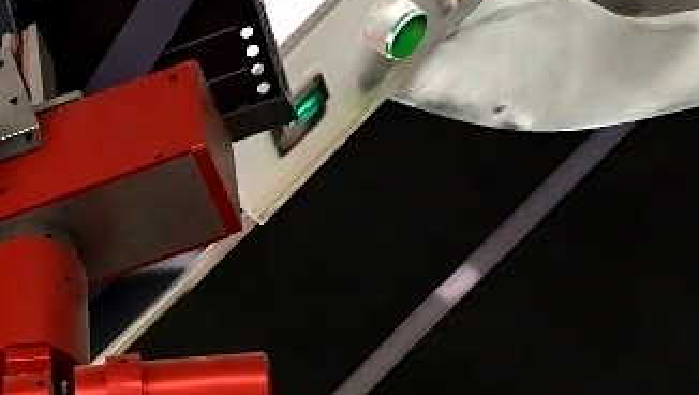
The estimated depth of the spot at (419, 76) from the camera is 1.77 meters.
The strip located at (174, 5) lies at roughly 1.48 meters from the camera.
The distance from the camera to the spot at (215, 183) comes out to 1.31 meters.
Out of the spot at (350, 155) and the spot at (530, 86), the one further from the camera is the spot at (350, 155).
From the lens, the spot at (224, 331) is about 2.44 meters away.
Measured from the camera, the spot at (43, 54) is 1.46 meters away.
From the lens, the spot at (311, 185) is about 2.48 meters away.
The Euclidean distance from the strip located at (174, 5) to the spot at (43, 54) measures 0.06 meters.
